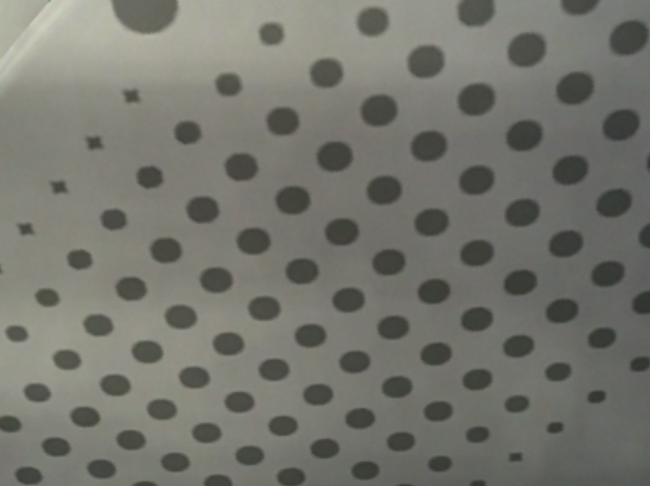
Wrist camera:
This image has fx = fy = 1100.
[request] Straight-line distance, the spot at pixel (581, 439) to the spot at pixel (130, 245) (cm)? Leave out the unit.
[reply] 4.2
[request] Need depth of the spot at pixel (581, 439) from the camera. Measure in cm. Leave out the unit.
[reply] 9.5
[request] What depth does the camera see the spot at pixel (482, 153) at (cm)? Leave out the unit.
[reply] 7.7
[request] I want to know how far the spot at pixel (130, 245) is from the camera. Measure in cm. Leave out the unit.
[reply] 8.0
[request] depth of the spot at pixel (106, 358)
Measure in cm. Leave out the unit.
[reply] 8.7
